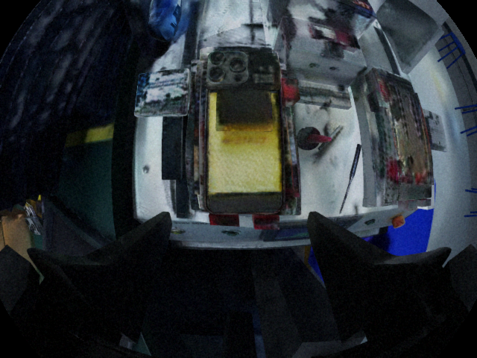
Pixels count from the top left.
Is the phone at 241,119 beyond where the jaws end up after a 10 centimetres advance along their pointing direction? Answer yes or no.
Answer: No.
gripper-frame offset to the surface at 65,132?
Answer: 20.8 centimetres left; 5.7 centimetres up; 7.1 centimetres forward.
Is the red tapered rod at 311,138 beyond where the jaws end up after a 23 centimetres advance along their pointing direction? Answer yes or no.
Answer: No.
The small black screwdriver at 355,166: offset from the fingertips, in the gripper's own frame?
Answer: 17.4 centimetres right; 1.4 centimetres down; 13.8 centimetres forward.
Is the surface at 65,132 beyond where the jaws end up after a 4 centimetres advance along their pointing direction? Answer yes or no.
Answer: Yes.
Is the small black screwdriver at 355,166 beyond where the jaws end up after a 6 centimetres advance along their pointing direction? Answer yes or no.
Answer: Yes.
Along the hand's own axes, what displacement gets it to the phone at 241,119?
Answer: 0.2 centimetres right; 5.0 centimetres up; 7.4 centimetres forward.
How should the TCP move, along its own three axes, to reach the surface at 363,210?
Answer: 19.8 centimetres right; 7.9 centimetres down; 11.6 centimetres forward.
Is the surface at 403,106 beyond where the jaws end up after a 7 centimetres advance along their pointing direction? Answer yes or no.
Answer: Yes.
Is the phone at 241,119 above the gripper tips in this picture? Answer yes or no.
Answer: Yes.
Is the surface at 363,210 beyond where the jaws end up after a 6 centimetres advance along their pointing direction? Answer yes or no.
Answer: Yes.
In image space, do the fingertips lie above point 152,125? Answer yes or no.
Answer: No.
